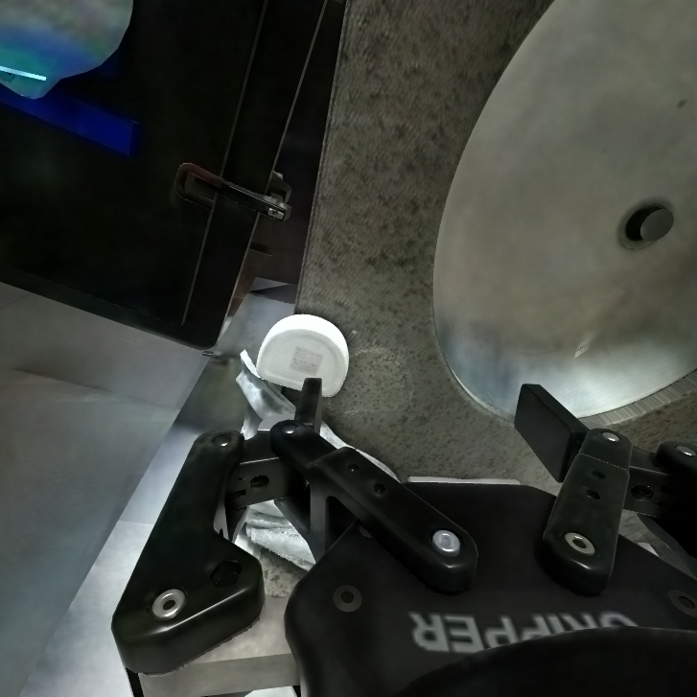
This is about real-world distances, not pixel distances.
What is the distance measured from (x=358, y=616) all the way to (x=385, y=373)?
0.971 ft

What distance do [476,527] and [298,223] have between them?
1156 millimetres

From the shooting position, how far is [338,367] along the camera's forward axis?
12.52 inches

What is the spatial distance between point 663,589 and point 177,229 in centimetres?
42.1

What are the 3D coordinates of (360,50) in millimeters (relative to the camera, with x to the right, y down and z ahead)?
(8, -190, 232)

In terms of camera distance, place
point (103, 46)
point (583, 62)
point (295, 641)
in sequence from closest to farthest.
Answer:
point (295, 641) → point (103, 46) → point (583, 62)

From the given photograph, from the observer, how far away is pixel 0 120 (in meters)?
0.325

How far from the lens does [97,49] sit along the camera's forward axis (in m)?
0.272

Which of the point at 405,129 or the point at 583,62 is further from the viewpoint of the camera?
the point at 583,62

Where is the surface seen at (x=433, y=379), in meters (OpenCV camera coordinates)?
(0.083, 0.030, 0.362)

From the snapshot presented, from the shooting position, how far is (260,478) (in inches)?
4.38

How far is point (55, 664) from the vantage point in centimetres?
33.4

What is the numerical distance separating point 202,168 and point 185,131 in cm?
3.2

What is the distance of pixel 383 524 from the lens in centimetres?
7.6

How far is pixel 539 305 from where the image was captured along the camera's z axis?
47.5 cm

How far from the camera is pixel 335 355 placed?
311 millimetres

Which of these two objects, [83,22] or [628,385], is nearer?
[83,22]

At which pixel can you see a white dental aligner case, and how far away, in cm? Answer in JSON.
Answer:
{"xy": [323, 344], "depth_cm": 30.6}
